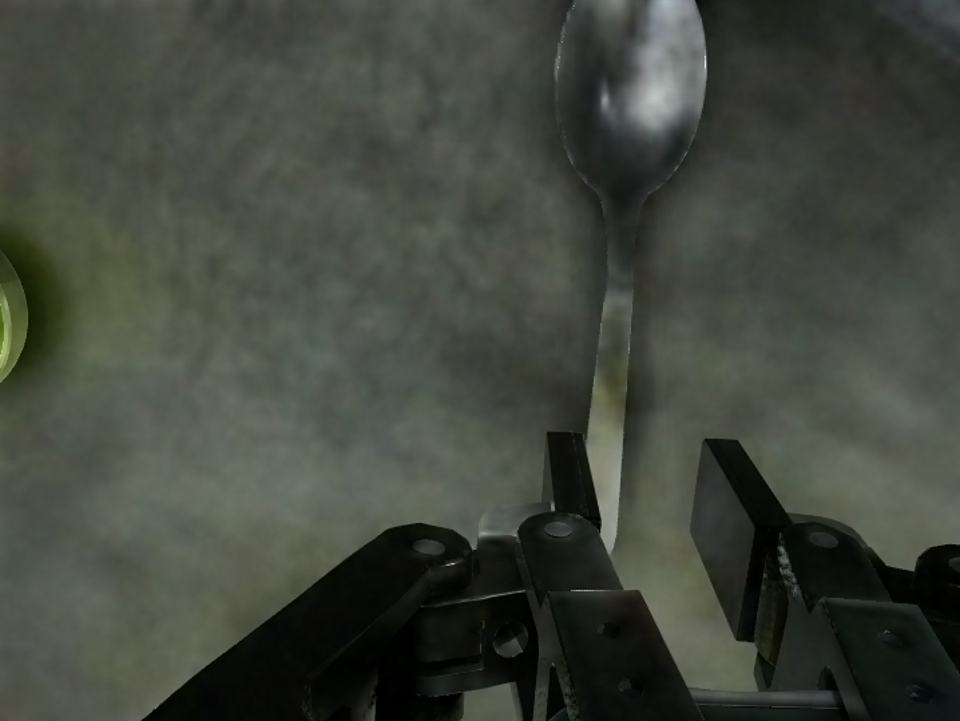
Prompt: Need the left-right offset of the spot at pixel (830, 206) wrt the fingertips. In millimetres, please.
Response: About 48 mm to the right, I think.

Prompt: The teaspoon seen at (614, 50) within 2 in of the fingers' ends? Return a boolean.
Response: False

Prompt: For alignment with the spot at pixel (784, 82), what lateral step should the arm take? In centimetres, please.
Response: Roughly 3.6 cm to the right.

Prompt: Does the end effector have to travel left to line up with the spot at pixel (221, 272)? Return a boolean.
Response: True

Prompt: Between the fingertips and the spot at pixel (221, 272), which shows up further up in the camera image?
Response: In the camera image, the spot at pixel (221, 272) appears further up.

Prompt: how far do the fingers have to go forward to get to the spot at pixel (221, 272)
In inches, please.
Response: Approximately 1.3 in.

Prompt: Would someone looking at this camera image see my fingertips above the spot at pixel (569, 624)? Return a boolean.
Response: True.

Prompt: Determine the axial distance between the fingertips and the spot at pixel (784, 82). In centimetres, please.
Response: That'd be 4.3 cm.

